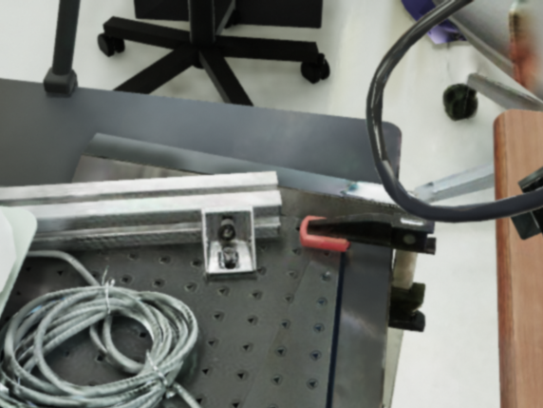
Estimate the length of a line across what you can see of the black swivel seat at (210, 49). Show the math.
Physical size ≈ 52.8 cm
Edges: (97, 37), (328, 62)
Size in the image = √((328 − 97)² + (62 − 37)²) = 232 px
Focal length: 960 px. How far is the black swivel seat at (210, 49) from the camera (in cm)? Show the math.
Distance from the camera = focal length × physical size / size in the image = 960 × 52.8 / 232 = 218.5 cm
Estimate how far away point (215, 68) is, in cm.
200.5
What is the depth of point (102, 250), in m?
0.761
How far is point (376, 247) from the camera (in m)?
0.788
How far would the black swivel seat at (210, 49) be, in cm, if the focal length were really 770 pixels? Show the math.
Distance from the camera = focal length × physical size / size in the image = 770 × 52.8 / 232 = 175.2 cm
